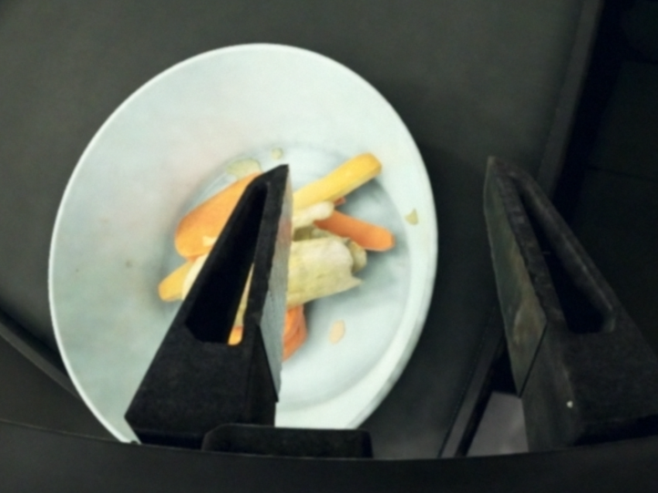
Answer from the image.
Question: How far is pixel (x=624, y=471) from me, looking through this camera, in inches?
Answer: 2.0in

Question: How far is pixel (x=160, y=16) from me, looking through this camera, in inches?
Answer: 9.1in

Question: How far is pixel (x=87, y=316) from me, looking through this camera, in inches?
Answer: 6.5in

Question: How far is pixel (x=176, y=72) from me, looking through this camera, in inches?
Answer: 6.3in

